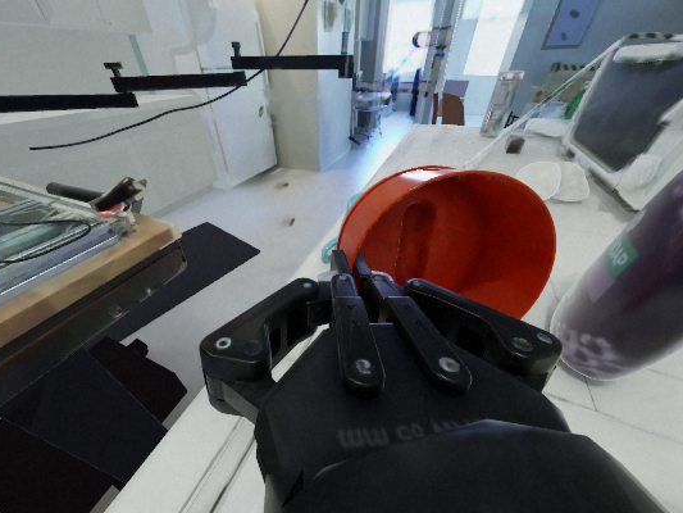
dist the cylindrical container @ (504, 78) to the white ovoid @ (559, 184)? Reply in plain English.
Around 47 centimeters.
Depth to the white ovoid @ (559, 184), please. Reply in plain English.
The white ovoid @ (559, 184) sits about 42 centimeters away.
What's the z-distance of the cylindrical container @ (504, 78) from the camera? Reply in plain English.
About 71 centimeters.
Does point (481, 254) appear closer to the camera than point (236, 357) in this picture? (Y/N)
N
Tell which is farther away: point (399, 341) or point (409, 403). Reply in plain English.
I think point (399, 341).
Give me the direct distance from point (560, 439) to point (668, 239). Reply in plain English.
Just about 18 centimeters.
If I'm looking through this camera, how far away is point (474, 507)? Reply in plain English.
Looks like 3 centimeters.
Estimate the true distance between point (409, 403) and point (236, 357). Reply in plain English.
Around 5 centimeters.
